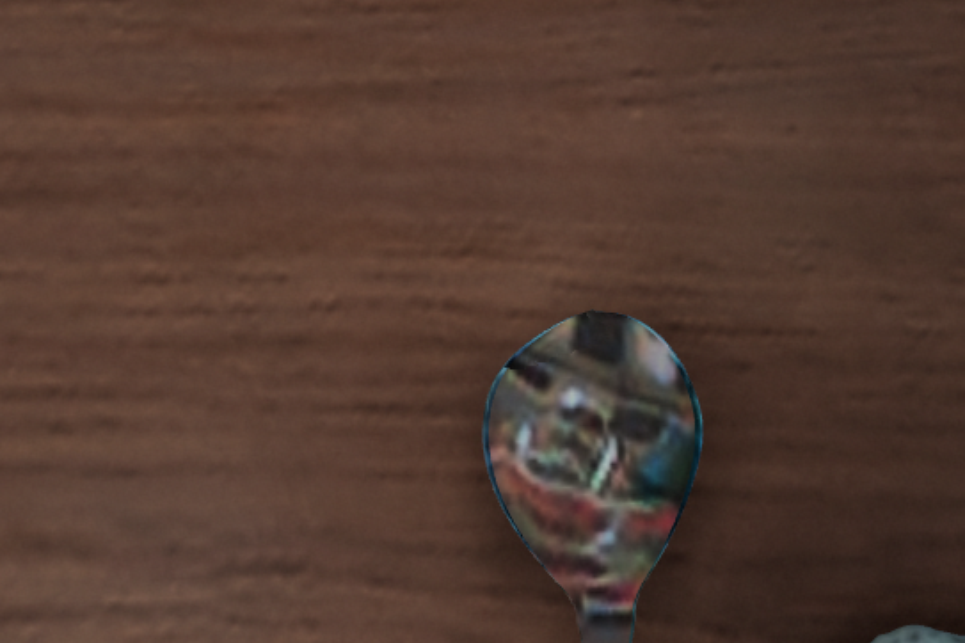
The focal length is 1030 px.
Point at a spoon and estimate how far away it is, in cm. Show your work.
Pixel: (622, 475)
Edge pixels: (521, 539), (699, 458)
Size in pixels = sqrt((699 - 521)^2 + (539 - 458)^2) = 196 px
Actual size: about 2.7 cm
Depth = focal length * actual size / size in pixels = 1030 * 2.7 / 196 = 14.2 cm
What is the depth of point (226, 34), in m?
0.182
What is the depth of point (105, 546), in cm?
15.7
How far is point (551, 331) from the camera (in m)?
0.138
